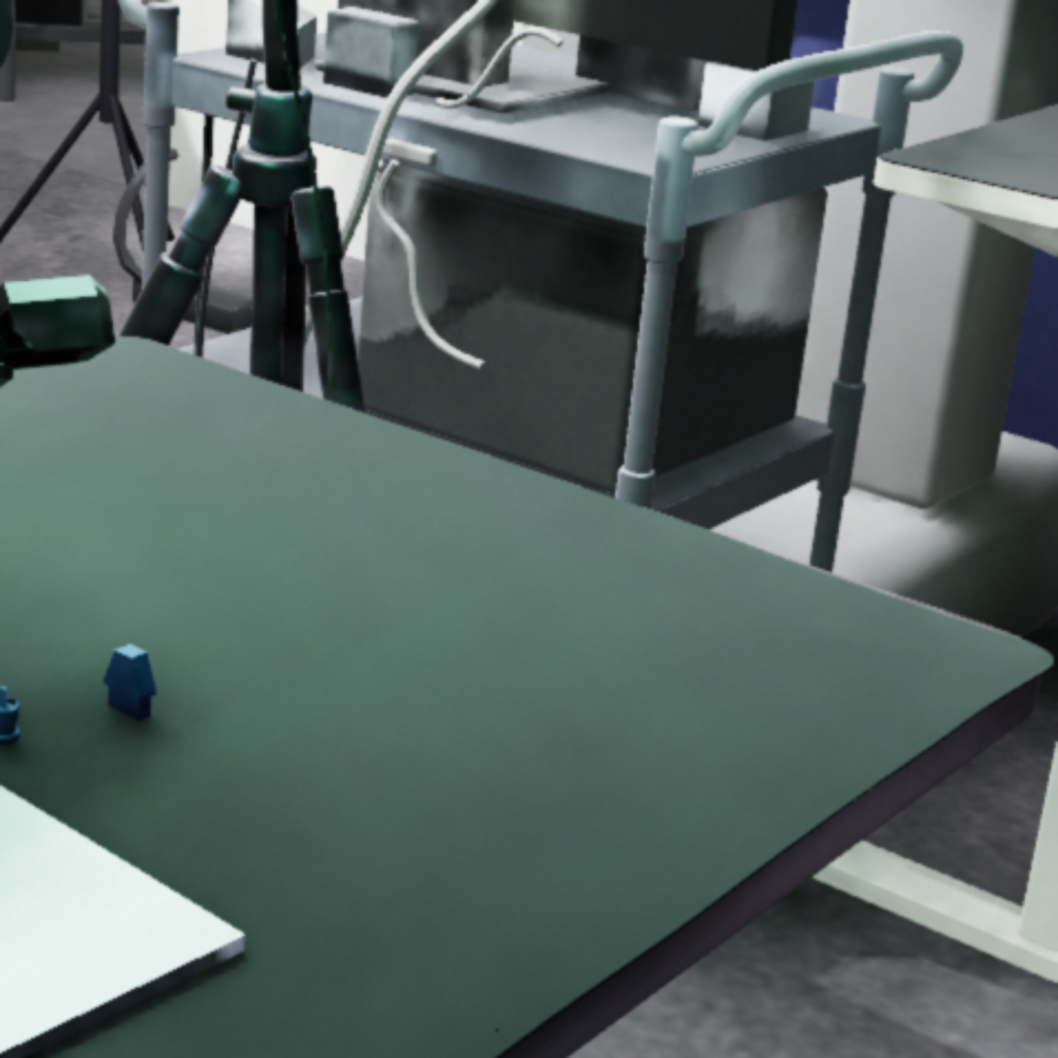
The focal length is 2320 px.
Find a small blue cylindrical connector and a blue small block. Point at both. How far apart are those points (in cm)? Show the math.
Small blue cylindrical connector: pixel (1, 718), depth ≈ 89.2 cm
Blue small block: pixel (127, 693), depth ≈ 92.2 cm
Difference in the image plane ≈ 4.6 cm
Depth difference = 92.2 − 89.2 = 3.0 cm
Total distance = √(difference in the image plane² + depth difference²) = √(4.6² + 3.0²) = 5.5 cm
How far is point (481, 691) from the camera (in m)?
0.969
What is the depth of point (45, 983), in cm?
73.8
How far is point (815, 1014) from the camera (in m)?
2.144
